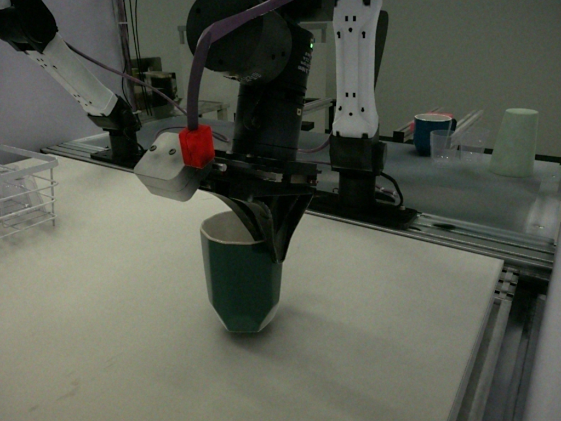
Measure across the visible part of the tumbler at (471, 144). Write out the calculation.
True span ≈ 5.6 cm
Edges: (459, 144), (485, 145)
Span in pixels = √((485 − 459)² + (145 − 144)²) = 26 px
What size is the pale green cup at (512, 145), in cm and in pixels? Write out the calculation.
True span ≈ 14.0 cm
Edges: (510, 177), (516, 108)
Span in pixels = √((516 − 510)² + (177 − 108)²) = 69 px
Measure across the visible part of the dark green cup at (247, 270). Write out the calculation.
True span ≈ 7.8 cm
Edges: (205, 276), (282, 266)
Span in pixels = √((282 − 205)² + (276 − 266)²) = 78 px
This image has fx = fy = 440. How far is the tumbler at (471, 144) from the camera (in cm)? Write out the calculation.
Depth = focal length × true span / span in pixels = 440 × 5.6 / 26 = 94.8 cm
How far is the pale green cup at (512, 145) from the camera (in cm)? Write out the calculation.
Depth = focal length × true span / span in pixels = 440 × 14.0 / 69 = 89.3 cm
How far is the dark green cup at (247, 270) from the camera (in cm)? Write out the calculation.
Depth = focal length × true span / span in pixels = 440 × 7.8 / 78 = 44.0 cm
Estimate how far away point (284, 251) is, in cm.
43.3
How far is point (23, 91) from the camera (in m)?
1.14
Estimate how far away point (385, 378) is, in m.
0.41
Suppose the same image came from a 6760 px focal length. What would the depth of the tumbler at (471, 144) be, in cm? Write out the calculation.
Depth = focal length × true span / span in pixels = 6760 × 5.6 / 26 = 1456.0 cm
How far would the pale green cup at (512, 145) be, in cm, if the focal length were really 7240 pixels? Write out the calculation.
Depth = focal length × true span / span in pixels = 7240 × 14.0 / 69 = 1469.0 cm
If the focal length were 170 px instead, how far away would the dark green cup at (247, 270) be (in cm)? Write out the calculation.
Depth = focal length × true span / span in pixels = 170 × 7.8 / 78 = 17.0 cm
